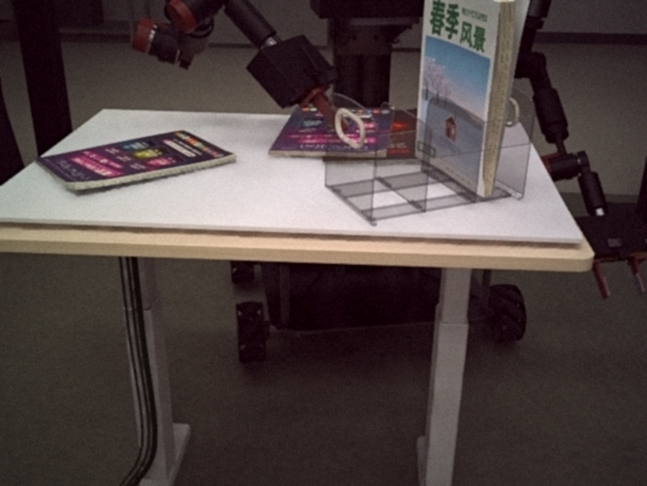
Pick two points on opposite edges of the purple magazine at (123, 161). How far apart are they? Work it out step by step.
Actual size ≈ 25.8 cm
Edge pixels: (51, 175), (213, 144)
Size in pixels = sqrt((213 - 51)^2 + (175 - 144)^2) = 165 px
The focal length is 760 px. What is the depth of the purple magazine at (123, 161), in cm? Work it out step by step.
Distance = focal length * actual size / size in pixels = 760 * 25.8 / 165 = 118.8 cm
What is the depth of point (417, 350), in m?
1.940
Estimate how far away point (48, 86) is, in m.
2.577
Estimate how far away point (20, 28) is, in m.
2.499
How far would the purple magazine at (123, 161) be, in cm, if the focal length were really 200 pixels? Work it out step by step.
Distance = focal length * actual size / size in pixels = 200 * 25.8 / 165 = 31.3 cm
